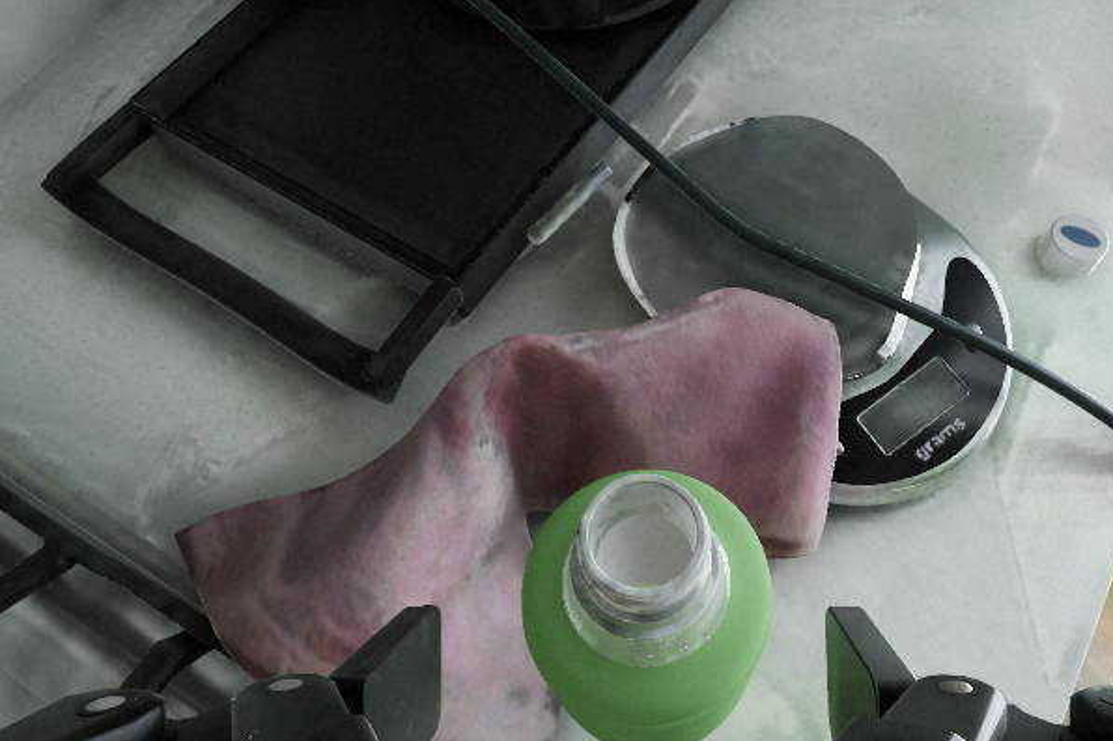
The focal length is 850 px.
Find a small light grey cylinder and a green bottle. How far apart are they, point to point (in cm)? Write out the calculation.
Small light grey cylinder: pixel (1067, 252), depth ≈ 42.6 cm
Green bottle: pixel (691, 573), depth ≈ 16.8 cm
Gap in the image plane ≈ 21.9 cm
Depth gap = 42.6 − 16.8 = 25.8 cm
Straight-line distance = √(gap in the image plane² + depth gap²) = √(21.9² + 25.8²) = 33.8 cm
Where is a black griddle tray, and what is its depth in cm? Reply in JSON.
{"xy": [361, 79], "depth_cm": 47.1}
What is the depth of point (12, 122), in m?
0.48
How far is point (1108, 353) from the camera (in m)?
0.42
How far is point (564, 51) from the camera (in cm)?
48.0
